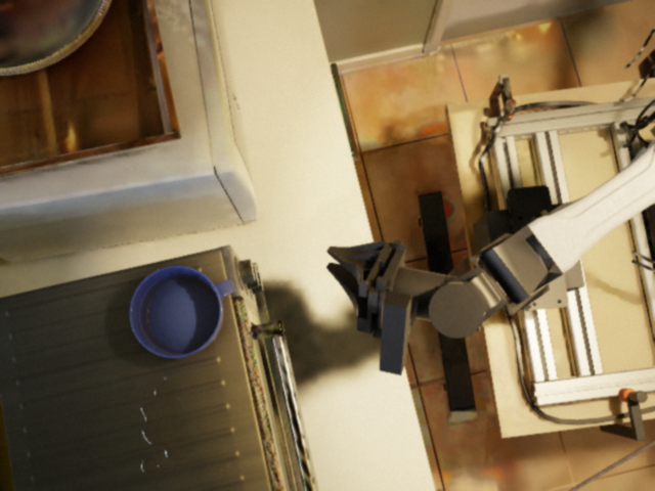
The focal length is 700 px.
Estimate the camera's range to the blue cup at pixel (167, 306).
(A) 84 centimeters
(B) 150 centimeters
(A)

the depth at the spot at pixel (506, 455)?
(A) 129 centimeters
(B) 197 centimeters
(B)

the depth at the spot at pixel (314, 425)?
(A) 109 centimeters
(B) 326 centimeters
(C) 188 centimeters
(A)

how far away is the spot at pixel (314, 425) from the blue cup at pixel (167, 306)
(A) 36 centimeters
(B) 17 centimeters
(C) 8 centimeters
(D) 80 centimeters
(A)

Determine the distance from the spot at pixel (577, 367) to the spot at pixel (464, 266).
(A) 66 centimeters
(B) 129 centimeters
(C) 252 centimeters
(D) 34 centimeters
(D)

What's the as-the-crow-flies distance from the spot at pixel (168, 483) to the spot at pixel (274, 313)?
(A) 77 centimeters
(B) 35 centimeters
(B)

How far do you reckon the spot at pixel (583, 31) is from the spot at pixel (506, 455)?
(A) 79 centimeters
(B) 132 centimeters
(B)

